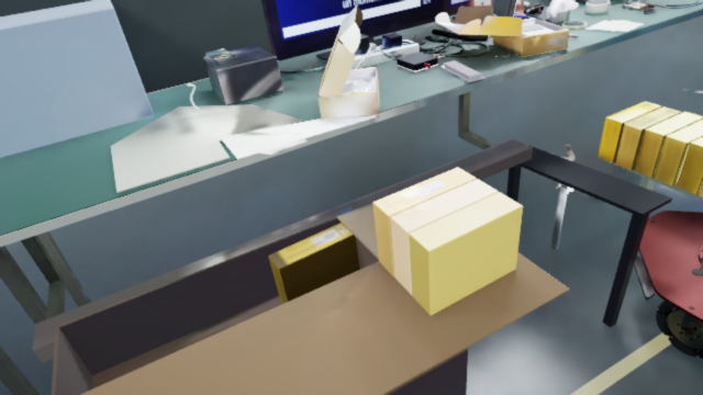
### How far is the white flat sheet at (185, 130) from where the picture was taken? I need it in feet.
From where the picture was taken, the white flat sheet at (185, 130) is about 4.3 feet away.

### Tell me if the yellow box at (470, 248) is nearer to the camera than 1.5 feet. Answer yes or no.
no

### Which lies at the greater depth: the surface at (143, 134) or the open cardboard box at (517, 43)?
In terms of distance to the camera, between the surface at (143, 134) and the open cardboard box at (517, 43) the larger belongs to the open cardboard box at (517, 43).

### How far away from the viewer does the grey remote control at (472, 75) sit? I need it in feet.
The grey remote control at (472, 75) appears at a camera distance of 4.5 feet.

